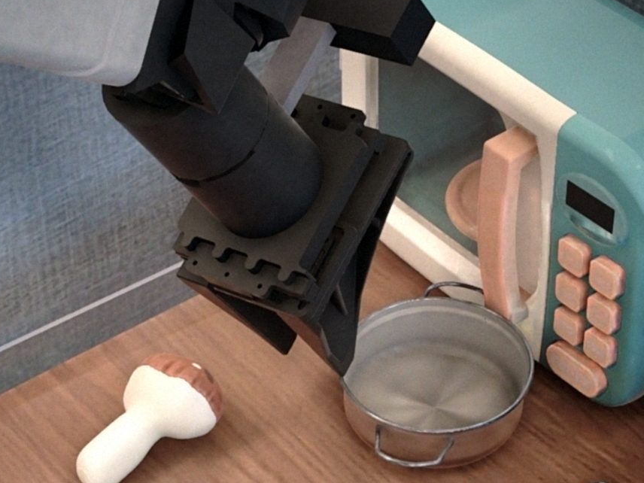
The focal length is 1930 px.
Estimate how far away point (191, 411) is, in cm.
94.3
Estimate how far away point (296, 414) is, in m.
0.982
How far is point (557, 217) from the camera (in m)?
0.933
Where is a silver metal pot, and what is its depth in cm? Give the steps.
Position in the image: (435, 403)
Edges: (348, 420), (527, 340)
Apparent span = sqrt((527 - 348)^2 + (420 - 340)^2) = 196 px
Real span ≈ 9.9 cm
Distance = focal length * real span / apparent span = 1930 * 9.9 / 196 = 97.5 cm
